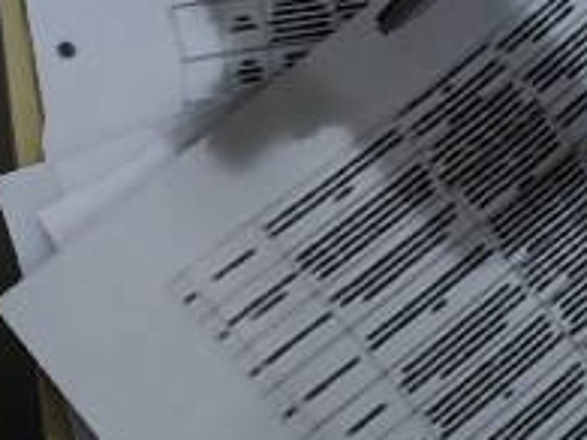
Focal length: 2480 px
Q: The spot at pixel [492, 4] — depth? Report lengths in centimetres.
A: 83.7 cm.
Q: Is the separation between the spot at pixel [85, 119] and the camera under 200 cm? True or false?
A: True.
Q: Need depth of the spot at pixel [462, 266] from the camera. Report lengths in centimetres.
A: 81.8 cm.
